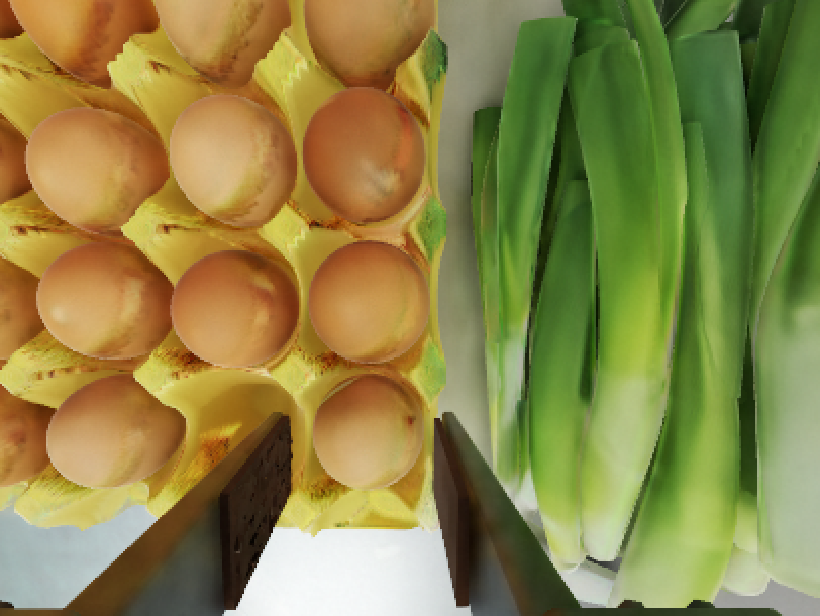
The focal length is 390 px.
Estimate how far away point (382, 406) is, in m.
0.14
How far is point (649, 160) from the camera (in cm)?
13.7
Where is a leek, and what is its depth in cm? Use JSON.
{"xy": [633, 241], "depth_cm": 13.8}
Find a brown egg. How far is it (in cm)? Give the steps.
Location: (352, 429)
Opposite edges: (368, 374), (368, 488)
Size in the image = 488 - 374 = 114 px
Real size ≈ 4.0 cm
Distance = focal length * real size / size in the image = 390 * 4.0 / 114 = 13.7 cm
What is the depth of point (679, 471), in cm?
13.3
